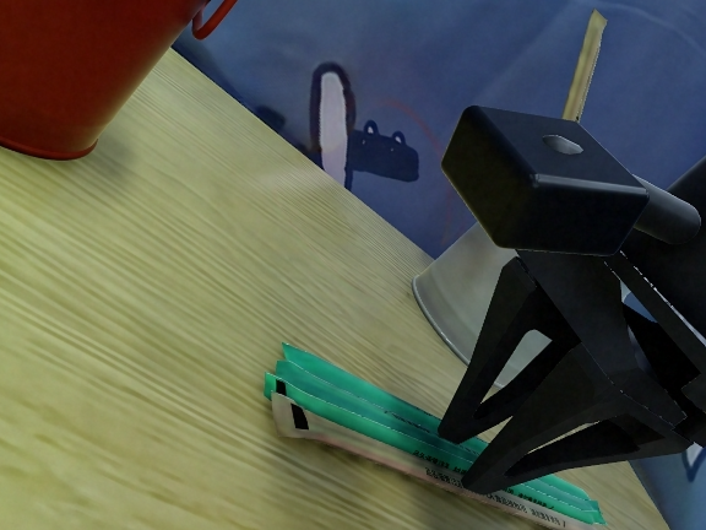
delta depth the green straw @ (x=456, y=465) vs the tan straw @ (x=287, y=411)? [centimeters] Answer in JSON.
Answer: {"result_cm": 6.6}
Quick one: depth of pixel (x=548, y=380)? [centimeters] Answer in JSON.
Answer: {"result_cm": 24.9}
depth of pixel (x=157, y=145)
[centimeters] Answer in JSON.
Answer: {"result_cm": 34.0}
Is the distance from the camera to pixel (x=93, y=350) smaller than the distance from the camera to pixel (x=259, y=160)? Answer in JSON.
Answer: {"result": true}
In terms of distance to the camera, which is greater: pixel (x=311, y=379) or pixel (x=206, y=144)? Answer in JSON.
Answer: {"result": "pixel (x=206, y=144)"}
Judging from the image, how far is the green straw @ (x=456, y=465) from the tan straw @ (x=287, y=411)? [centimeters] Answer in JSON.
Answer: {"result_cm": 10.0}
For this image, determine the depth of pixel (x=498, y=290). [centimeters] Answer in JSON.
Answer: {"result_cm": 27.8}
